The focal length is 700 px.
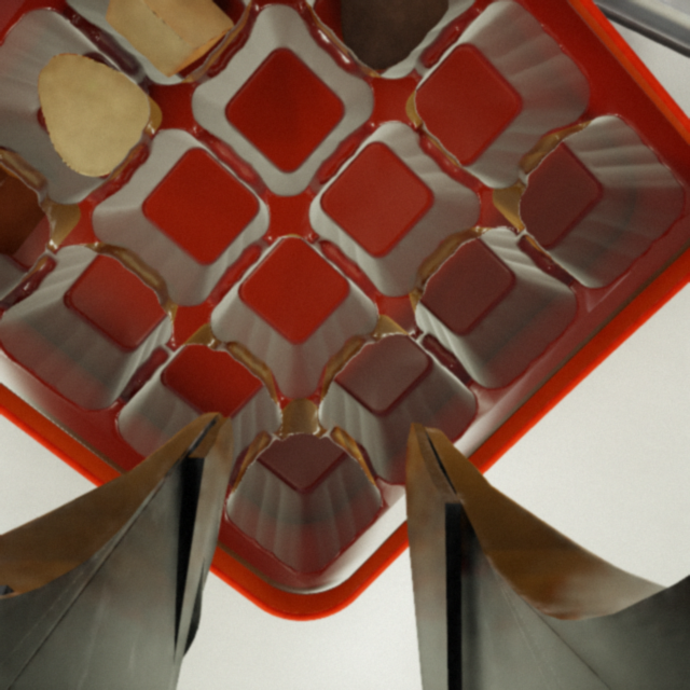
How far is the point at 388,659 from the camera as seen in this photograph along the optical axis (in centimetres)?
29.2

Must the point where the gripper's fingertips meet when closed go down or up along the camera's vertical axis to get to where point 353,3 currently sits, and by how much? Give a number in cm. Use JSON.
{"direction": "up", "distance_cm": 11.2}

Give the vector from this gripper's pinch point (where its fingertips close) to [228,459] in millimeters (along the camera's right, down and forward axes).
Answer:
(-20, 10, 4)

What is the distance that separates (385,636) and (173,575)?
199 mm

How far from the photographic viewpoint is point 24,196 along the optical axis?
0.214 metres

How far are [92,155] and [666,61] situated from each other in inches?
7.43

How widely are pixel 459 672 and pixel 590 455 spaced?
0.193 meters

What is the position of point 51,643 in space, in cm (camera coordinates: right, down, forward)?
(-2.8, 2.9, 6.8)

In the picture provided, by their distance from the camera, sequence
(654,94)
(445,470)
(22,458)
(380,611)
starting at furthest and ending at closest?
1. (380,611)
2. (22,458)
3. (654,94)
4. (445,470)

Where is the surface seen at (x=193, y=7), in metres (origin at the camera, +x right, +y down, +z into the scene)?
(-0.044, -0.099, 0.206)

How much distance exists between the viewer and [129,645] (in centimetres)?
9.3

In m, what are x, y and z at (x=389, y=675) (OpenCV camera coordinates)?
(0.019, 0.139, 0.295)

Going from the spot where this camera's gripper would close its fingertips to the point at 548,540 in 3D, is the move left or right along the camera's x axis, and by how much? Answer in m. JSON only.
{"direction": "right", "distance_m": 0.030}

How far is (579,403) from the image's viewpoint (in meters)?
0.267

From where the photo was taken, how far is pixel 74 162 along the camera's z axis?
0.209 metres

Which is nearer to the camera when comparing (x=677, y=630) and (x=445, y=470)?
(x=677, y=630)

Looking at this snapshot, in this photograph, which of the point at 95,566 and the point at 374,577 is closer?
the point at 95,566

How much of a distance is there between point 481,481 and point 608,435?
0.595ft

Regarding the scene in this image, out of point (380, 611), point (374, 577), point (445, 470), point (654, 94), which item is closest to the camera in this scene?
point (445, 470)

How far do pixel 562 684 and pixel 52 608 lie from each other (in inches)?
1.83

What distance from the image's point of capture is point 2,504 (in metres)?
0.261

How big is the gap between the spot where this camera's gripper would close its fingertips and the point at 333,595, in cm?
10.5

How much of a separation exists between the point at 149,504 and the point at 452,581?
4.3 cm

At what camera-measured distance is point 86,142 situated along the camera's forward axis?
209mm

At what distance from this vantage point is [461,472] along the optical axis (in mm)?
114

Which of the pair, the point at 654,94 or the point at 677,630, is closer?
the point at 677,630

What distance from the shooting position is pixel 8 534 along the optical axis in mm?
82
